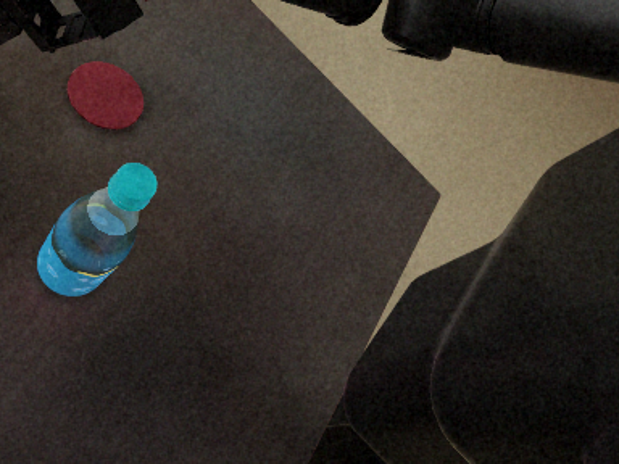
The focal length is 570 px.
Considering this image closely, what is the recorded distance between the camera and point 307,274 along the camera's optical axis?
75.3cm

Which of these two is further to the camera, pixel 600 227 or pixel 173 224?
pixel 173 224

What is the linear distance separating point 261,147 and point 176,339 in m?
0.292

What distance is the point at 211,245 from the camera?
688 millimetres

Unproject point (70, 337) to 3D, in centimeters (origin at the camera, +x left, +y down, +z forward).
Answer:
(24.1, 10.6, 56.5)

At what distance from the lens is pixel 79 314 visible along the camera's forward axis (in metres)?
0.577

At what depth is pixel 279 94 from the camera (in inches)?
32.70

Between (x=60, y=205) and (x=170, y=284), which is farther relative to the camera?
(x=170, y=284)

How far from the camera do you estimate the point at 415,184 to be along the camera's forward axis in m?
0.929

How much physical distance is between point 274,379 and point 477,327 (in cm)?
41.3

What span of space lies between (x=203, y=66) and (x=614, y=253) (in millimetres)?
625

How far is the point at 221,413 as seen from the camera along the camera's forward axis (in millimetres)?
627

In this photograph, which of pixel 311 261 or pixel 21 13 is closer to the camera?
pixel 21 13

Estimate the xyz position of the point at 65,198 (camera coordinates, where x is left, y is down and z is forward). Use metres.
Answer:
(0.264, -0.036, 0.607)

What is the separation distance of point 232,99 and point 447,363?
56.4cm

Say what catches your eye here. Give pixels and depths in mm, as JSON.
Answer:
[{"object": "red round coaster", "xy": [115, 105], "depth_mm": 672}, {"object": "blue bottle", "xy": [99, 227], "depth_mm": 444}]

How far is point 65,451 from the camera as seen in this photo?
53.0cm

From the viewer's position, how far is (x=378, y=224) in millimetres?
854
